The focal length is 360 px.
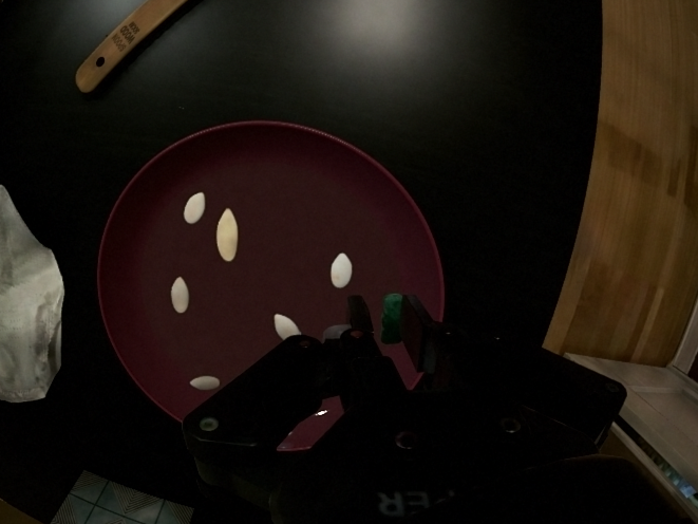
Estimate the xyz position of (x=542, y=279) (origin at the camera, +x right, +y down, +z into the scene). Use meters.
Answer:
(0.121, 0.011, 0.202)

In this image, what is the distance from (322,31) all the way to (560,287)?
0.680 ft

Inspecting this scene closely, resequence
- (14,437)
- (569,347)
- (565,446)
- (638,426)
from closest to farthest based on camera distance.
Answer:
1. (565,446)
2. (14,437)
3. (638,426)
4. (569,347)

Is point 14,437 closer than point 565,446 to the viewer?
No

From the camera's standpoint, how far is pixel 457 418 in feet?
0.28

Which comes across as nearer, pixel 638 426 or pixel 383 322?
pixel 383 322

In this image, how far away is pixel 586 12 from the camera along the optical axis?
0.16m

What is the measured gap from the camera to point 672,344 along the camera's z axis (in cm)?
113.3

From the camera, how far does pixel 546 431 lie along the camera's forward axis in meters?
0.08

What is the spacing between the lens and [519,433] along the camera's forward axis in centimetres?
6.9

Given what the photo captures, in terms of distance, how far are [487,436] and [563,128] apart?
0.19m

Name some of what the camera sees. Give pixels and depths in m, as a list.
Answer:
- white napkin (15, 353): 0.182 m
- pumpkin seed (340, 278): 0.185 m

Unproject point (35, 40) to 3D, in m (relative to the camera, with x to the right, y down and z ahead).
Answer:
(-0.202, -0.143, 0.135)

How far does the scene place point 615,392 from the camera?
84mm

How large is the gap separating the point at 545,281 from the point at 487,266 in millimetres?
45

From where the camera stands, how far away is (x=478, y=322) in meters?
0.21

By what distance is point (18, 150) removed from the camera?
154 millimetres

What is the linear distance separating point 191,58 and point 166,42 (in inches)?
0.78
